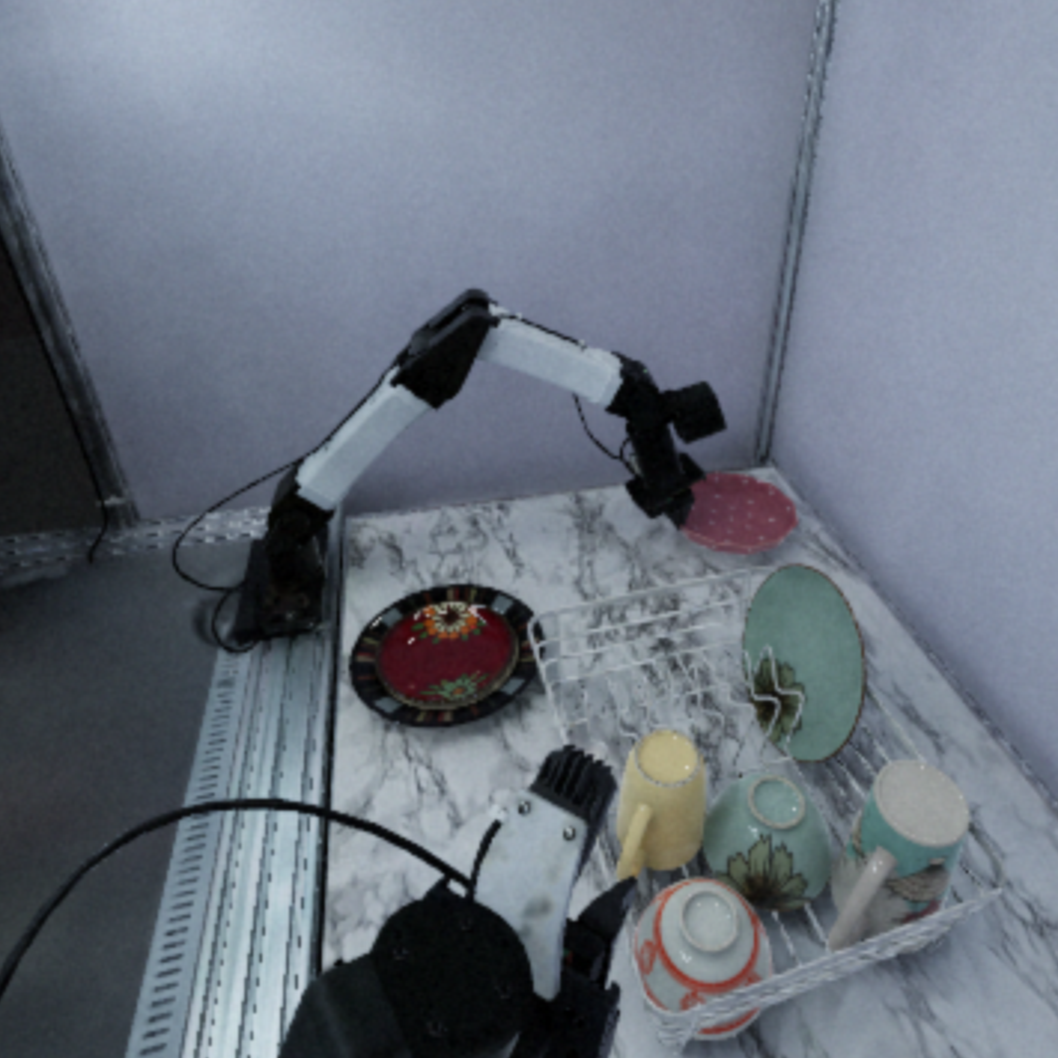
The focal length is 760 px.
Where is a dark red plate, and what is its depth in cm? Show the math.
Location: (454, 630)
Edges: (375, 651), (515, 651)
Apparent size = 515 - 375 = 140 px
Actual size ≈ 16.4 cm
Distance = focal length * actual size / apparent size = 760 * 16.4 / 140 = 89.0 cm
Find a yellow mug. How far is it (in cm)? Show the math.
Location: (663, 782)
Edges: (661, 727), (661, 870)
Apparent size = 870 - 727 = 143 px
Actual size ≈ 12.4 cm
Distance = focal length * actual size / apparent size = 760 * 12.4 / 143 = 65.9 cm
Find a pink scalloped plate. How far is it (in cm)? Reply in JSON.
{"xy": [770, 514], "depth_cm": 118.4}
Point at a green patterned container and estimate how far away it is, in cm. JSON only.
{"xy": [767, 859], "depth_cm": 65.1}
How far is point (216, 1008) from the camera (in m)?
0.605
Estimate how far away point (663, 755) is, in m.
0.668
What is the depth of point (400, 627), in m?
0.934
